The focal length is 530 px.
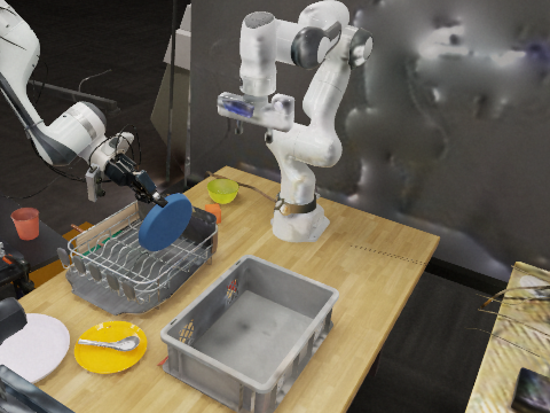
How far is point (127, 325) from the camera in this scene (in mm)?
1375

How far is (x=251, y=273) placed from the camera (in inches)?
59.33

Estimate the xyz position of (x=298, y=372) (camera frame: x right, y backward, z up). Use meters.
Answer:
(0.056, -1.282, -0.403)

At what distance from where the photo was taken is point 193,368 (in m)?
1.212

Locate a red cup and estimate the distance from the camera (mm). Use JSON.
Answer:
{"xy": [28, 232], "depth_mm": 1574}

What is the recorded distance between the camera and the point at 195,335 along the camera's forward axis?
1.340 m

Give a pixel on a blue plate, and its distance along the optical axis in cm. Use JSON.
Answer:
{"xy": [159, 230], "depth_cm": 139.8}

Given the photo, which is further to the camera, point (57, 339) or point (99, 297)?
point (99, 297)

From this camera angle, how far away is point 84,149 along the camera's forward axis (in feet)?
4.437

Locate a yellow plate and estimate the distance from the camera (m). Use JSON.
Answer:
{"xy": [99, 363], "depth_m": 1.264}

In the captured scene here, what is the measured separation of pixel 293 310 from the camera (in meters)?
1.481

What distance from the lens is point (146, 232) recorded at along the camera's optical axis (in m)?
1.358

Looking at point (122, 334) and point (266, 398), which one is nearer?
point (266, 398)

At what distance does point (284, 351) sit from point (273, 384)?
0.795 ft

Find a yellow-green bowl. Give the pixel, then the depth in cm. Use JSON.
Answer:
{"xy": [227, 191], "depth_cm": 201.4}

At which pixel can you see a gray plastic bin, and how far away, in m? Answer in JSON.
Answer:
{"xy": [270, 351], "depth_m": 1.345}

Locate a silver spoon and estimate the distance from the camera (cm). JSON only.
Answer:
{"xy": [135, 341], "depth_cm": 130.9}

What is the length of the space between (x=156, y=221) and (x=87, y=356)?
0.371 meters

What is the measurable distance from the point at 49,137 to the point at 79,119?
0.083 metres

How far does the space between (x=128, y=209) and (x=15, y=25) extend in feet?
2.224

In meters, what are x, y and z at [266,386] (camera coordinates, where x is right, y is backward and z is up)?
(-0.019, -1.103, -0.376)

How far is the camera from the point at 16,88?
118.4 centimetres

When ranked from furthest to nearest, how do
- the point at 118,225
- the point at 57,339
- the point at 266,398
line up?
1. the point at 118,225
2. the point at 57,339
3. the point at 266,398
